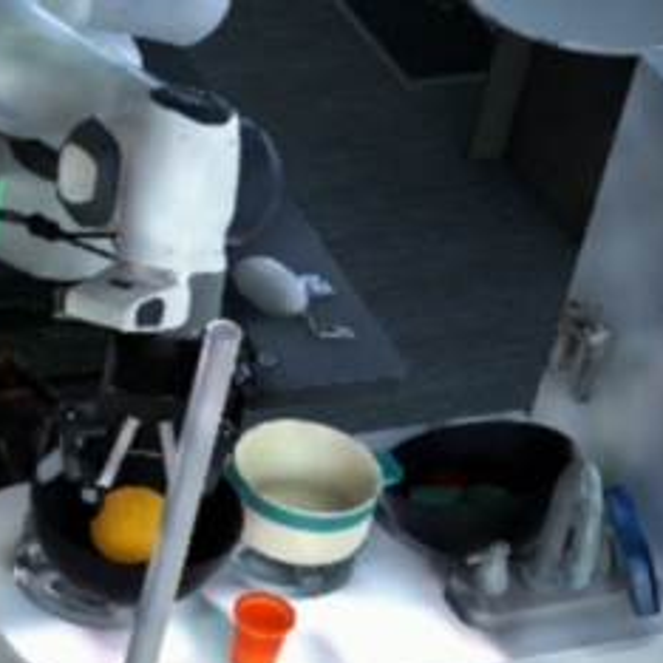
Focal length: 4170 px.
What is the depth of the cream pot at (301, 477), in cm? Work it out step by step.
Actual size ≈ 12.2 cm
Edge pixels: (232, 457), (367, 524)
Size in pixels = √((367 - 232)² + (524 - 457)²) = 151 px
Distance = focal length · actual size / size in pixels = 4170 · 12.2 / 151 = 336.9 cm
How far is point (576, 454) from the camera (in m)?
3.466
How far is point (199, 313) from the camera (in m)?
3.221
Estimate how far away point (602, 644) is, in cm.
340.0
